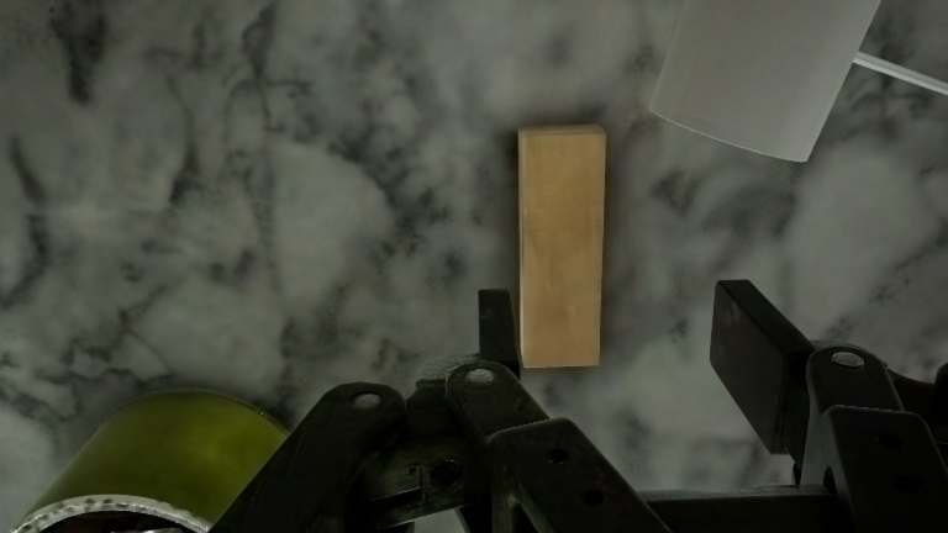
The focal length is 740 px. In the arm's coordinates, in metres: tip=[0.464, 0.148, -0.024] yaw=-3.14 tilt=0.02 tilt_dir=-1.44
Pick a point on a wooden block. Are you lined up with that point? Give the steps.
Wooden block: at (559, 263)
Where the gripper would land: (573, 242)
Error right in the picture ≈ -0.004 m
Error up in the picture ≈ -0.007 m
Picture right, in the arm's axes = (cos(yaw), sin(yaw)) = (cos(-3.14), sin(-3.14)) = (-1.000, -0.002)
Picture up, in the arm's axes = (-sin(yaw), cos(yaw)) = (0.002, -1.000)
Move = error right × picture right + error up × picture up = -0.004 × (-1.000, -0.002) + (-0.007) × (0.002, -1.000) = (0.004, 0.007) m
Target = tip + move = (0.464, 0.148) + (0.004, 0.007) = (0.468, 0.155) m
Length of the move = √(0.004² + 0.007²) = 0.008 m
Lined up (within 0.02 m)? 0.008 < 0.02, so yes
